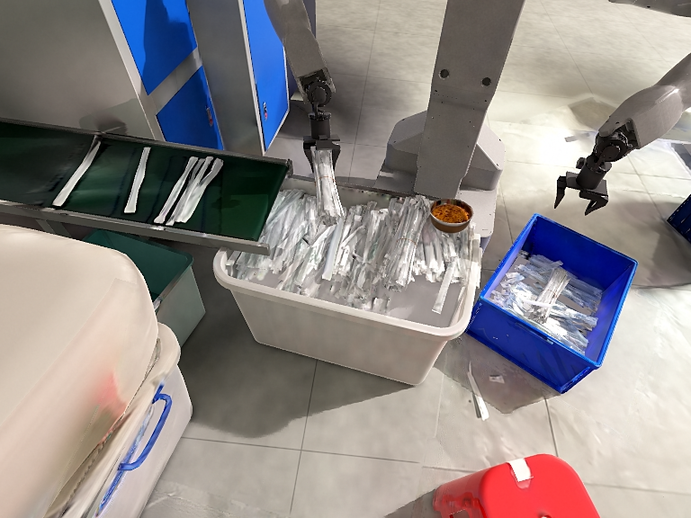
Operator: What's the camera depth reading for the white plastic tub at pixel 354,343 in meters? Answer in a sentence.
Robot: The camera is 1.17 m from the white plastic tub at pixel 354,343.
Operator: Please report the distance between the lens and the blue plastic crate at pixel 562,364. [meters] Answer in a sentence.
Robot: I'd estimate 1.24 m.
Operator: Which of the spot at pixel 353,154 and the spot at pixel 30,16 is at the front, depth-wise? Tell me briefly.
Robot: Closer: the spot at pixel 30,16
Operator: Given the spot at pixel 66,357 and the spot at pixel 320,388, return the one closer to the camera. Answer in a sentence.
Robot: The spot at pixel 66,357 is nearer the lens.
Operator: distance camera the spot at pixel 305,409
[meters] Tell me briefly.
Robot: Approximately 1.28 m.
